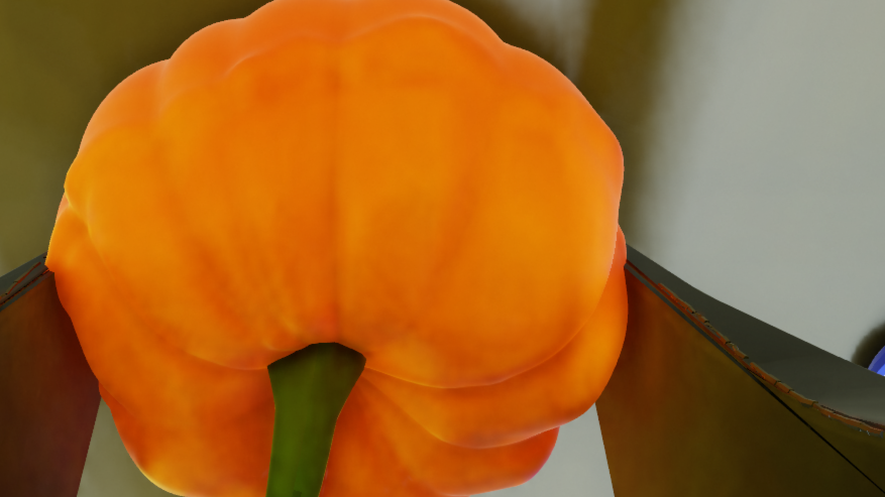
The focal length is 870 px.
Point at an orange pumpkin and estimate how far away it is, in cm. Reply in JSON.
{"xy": [217, 248], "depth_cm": 9.9}
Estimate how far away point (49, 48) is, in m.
0.150
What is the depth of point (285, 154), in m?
0.099
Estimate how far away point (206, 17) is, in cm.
14.8
